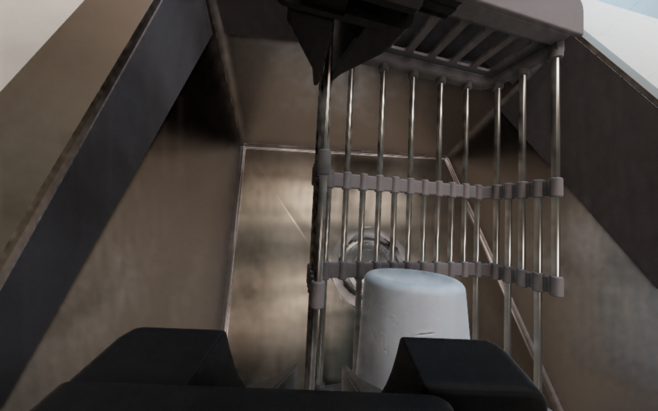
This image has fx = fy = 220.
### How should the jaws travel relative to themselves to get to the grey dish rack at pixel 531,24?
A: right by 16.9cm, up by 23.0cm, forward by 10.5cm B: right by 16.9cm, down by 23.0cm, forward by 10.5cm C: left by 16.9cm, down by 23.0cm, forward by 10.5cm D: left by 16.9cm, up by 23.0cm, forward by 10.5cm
A

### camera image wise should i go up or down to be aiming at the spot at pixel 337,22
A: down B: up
B

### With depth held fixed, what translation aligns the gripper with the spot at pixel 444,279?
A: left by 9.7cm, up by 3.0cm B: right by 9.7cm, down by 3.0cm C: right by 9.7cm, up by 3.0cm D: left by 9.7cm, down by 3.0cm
C

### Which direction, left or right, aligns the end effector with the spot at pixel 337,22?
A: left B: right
B

